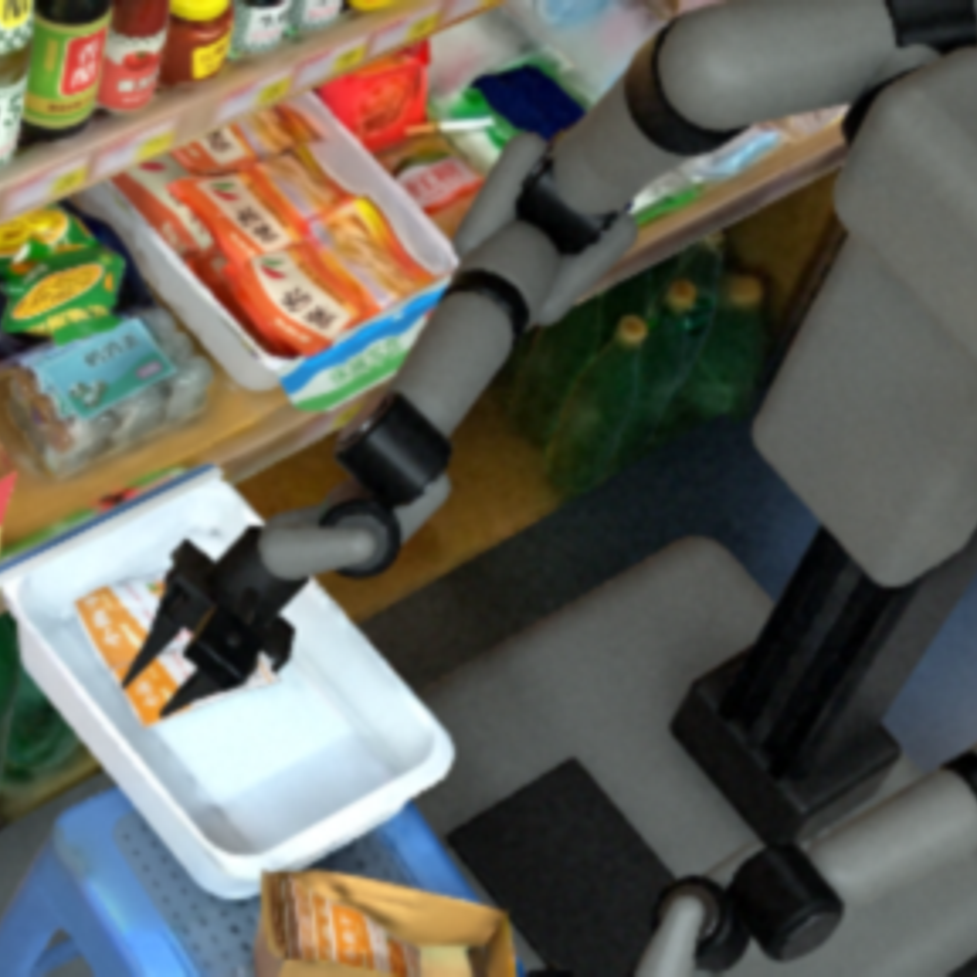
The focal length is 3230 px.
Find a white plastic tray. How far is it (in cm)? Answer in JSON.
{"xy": [290, 795], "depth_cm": 246.8}
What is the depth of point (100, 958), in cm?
241.3
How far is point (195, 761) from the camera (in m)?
2.47
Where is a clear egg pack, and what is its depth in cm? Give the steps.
Location: (96, 395)
Opposite edges: (23, 431), (192, 350)
Size in the image = sqrt((192 - 23)^2 + (431 - 350)^2) = 187 px
True size ≈ 15.1 cm
Depth = focal length * true size / size in the image = 3230 * 15.1 / 187 = 260.8 cm
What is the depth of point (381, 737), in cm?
250.4
